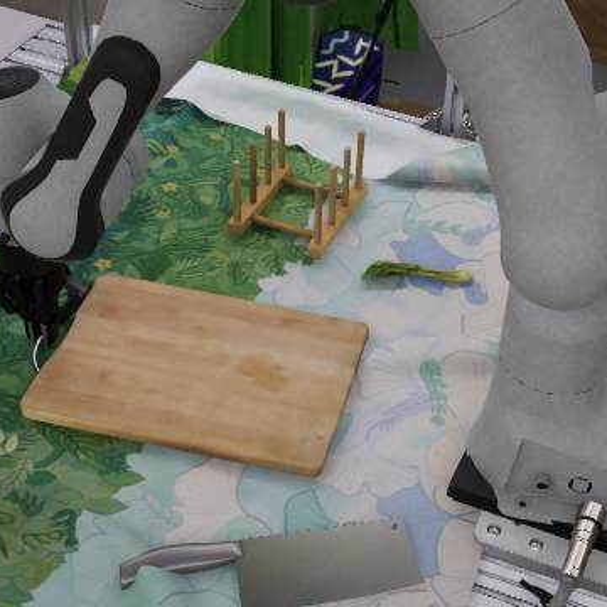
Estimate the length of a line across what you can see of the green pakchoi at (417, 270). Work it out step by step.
True size ≈ 13.5 cm
Opposite edges: (367, 269), (473, 273)
Size in pixels = √((473 − 367)² + (273 − 269)²) = 106 px
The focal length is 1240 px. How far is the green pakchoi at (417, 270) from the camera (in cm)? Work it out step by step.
Depth = focal length × true size / size in pixels = 1240 × 13.5 / 106 = 157.9 cm
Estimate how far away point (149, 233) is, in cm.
161.0
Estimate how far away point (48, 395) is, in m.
1.36
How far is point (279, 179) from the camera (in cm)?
169.3
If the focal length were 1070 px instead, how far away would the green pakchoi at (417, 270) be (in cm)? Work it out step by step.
Depth = focal length × true size / size in pixels = 1070 × 13.5 / 106 = 136.3 cm
